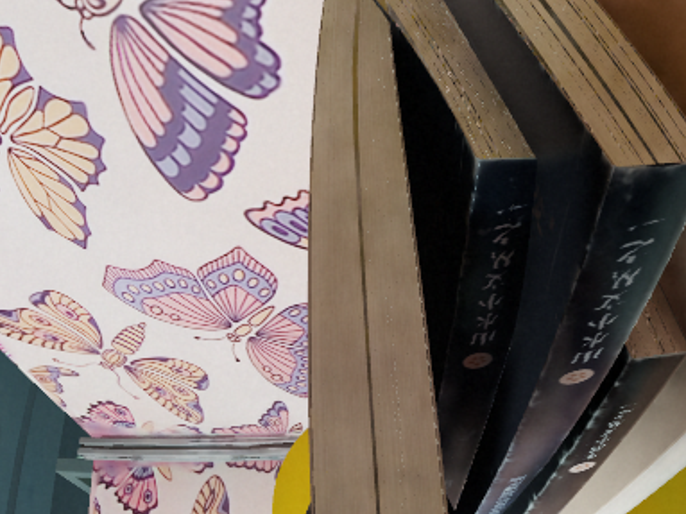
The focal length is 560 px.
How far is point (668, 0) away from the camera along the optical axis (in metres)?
0.074

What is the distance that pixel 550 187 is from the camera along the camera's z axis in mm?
66

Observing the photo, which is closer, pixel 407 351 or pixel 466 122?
pixel 407 351

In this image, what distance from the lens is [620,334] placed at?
0.070m

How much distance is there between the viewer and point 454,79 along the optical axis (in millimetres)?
87

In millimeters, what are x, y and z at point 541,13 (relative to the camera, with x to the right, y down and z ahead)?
(27, -33, 68)

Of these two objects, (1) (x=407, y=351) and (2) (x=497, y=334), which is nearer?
(1) (x=407, y=351)

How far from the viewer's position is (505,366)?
0.102 m

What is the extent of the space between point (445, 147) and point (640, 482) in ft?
0.269

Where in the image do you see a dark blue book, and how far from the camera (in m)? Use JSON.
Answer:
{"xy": [609, 203], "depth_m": 0.051}

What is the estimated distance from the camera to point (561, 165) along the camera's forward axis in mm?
60

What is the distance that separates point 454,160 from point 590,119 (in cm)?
3.0

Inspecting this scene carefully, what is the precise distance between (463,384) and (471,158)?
0.049 meters

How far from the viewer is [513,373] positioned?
3.79 inches

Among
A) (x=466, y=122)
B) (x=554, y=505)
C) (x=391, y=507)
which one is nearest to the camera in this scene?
(x=391, y=507)

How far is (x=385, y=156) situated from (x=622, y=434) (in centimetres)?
7.3

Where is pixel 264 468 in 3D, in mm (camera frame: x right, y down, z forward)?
(-125, 330, 831)

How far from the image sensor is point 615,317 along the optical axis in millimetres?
67
